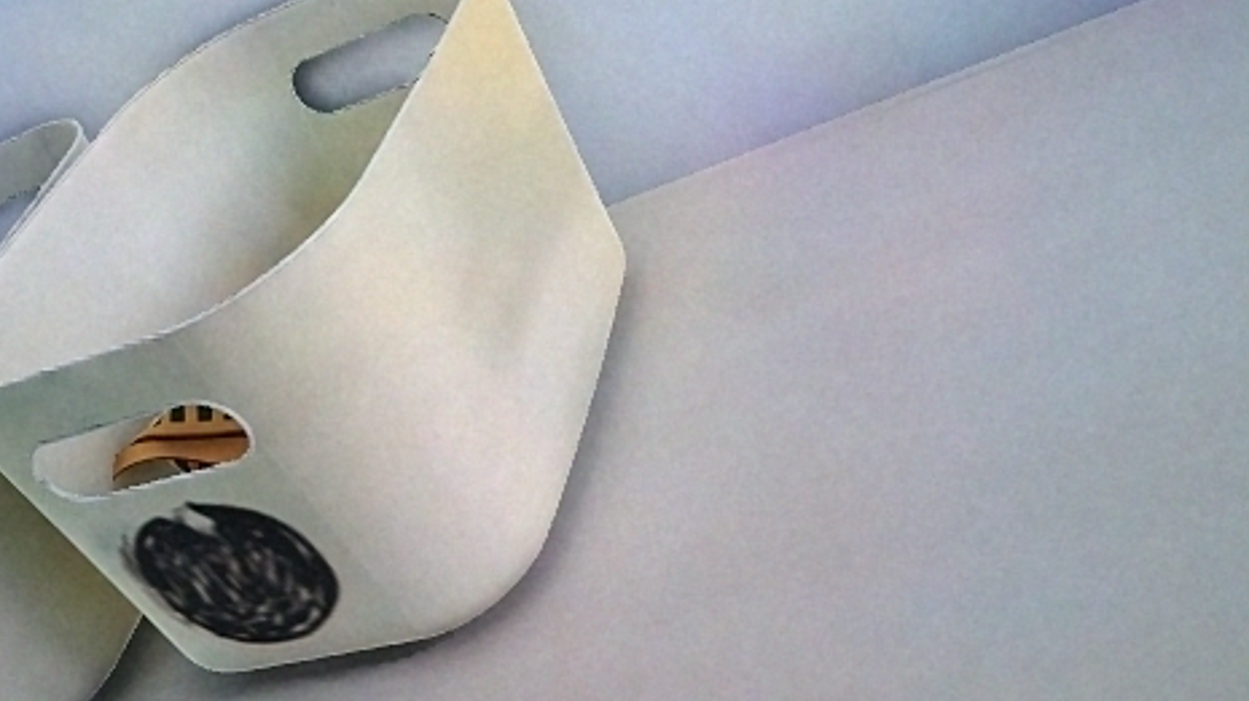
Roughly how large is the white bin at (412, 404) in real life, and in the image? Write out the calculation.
Real span ≈ 22.5 cm
Edges: (101, 569), (555, 102)
Span in pixels = √((555 - 101)² + (569 - 102)²) = 651 px
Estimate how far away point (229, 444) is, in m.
0.550
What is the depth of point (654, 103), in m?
0.654
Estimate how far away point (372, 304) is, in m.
0.446
